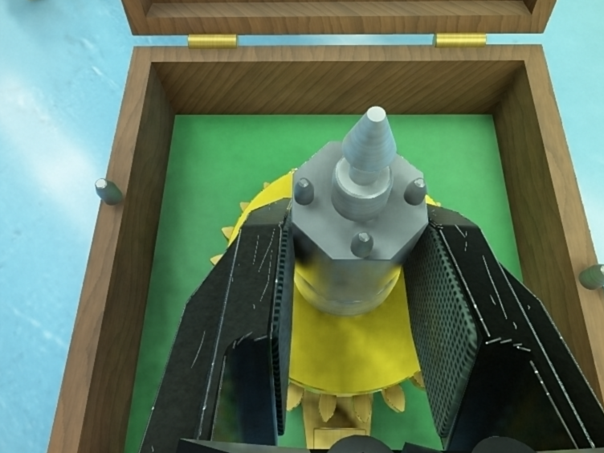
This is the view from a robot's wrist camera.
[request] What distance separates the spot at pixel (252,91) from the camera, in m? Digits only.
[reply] 0.178
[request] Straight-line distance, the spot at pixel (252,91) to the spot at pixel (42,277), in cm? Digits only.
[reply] 11.1
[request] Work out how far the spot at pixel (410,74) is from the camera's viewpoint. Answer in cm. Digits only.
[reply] 16.7
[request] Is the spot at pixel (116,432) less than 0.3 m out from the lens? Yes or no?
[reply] Yes.
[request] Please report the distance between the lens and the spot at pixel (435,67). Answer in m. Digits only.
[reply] 0.164
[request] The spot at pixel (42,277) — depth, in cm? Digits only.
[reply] 17.9
